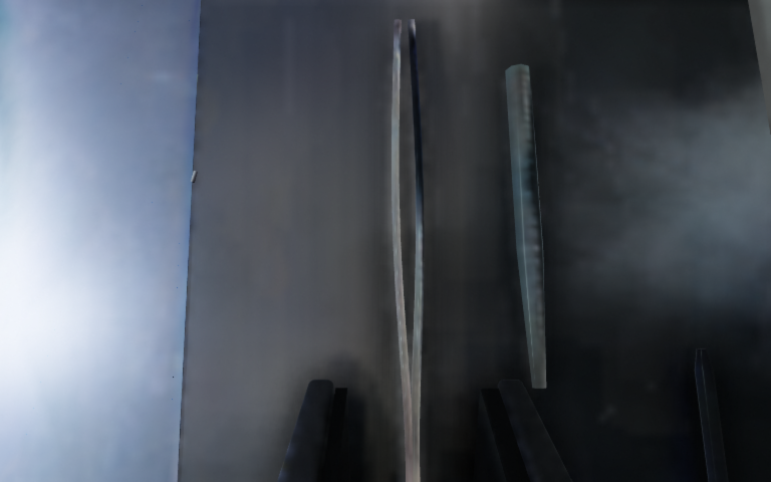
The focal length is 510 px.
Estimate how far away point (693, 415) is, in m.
0.100
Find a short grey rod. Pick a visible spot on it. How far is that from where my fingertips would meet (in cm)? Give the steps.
Where the fingertips would meet: pixel (414, 451), depth ≈ 9.0 cm
Short grey rod: pixel (535, 267), depth ≈ 10.1 cm
Ahead = object depth - fingertip depth = 10.1 - 9.0 = 1.1 cm
Right of the fingertips ≈ 2.5 cm
Down from the fingertips ≈ -3.2 cm
Distance = √(ahead² + right² + down²) = √(1.1² + 2.5² + (-3.2)²) = 4.2 cm
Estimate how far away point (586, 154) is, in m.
0.111
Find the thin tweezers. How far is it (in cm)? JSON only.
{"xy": [414, 460], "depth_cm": 9.3}
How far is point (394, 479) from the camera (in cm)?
9.8
